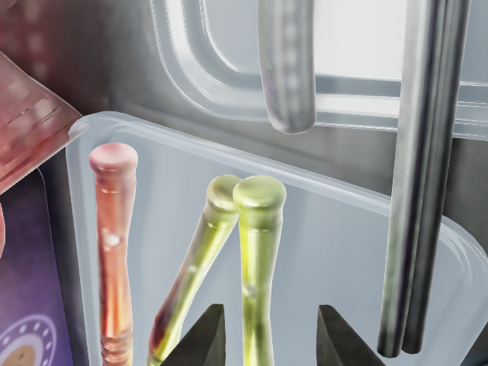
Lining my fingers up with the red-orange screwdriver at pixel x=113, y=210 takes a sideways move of 3.9 cm left.
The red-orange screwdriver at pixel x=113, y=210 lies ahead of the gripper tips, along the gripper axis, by 1.4 cm.
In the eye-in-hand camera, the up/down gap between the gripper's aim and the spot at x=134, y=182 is 2.8 cm up.
